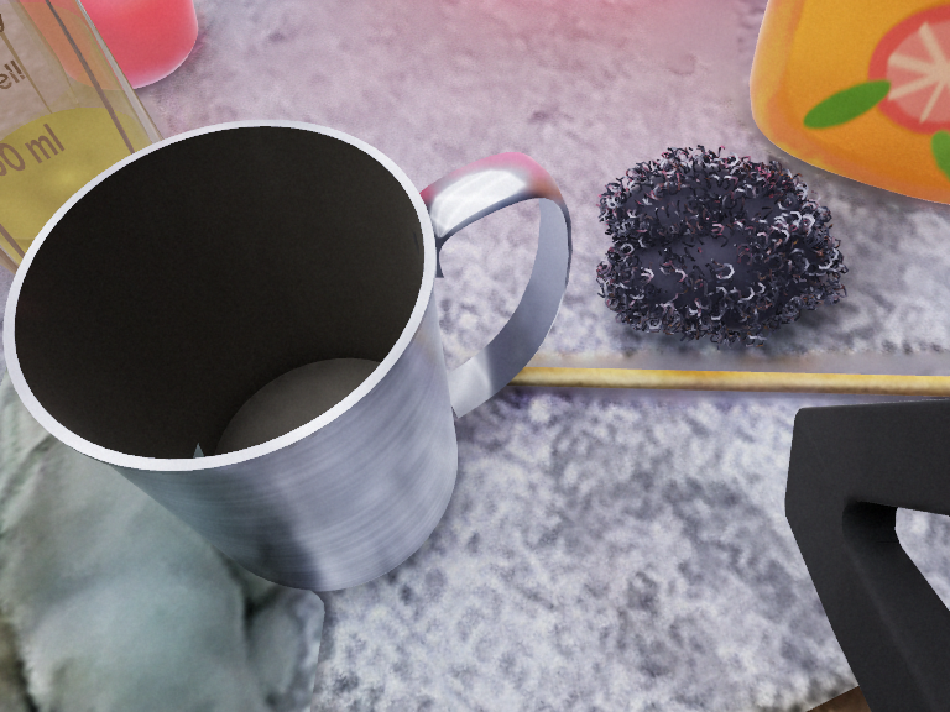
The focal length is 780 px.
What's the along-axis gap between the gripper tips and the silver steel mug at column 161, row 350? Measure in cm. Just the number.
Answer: 9.8
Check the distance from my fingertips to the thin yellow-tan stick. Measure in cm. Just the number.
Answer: 16.1
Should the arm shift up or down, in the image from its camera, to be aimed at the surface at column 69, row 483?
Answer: down
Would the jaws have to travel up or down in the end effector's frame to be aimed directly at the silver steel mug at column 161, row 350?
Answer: down
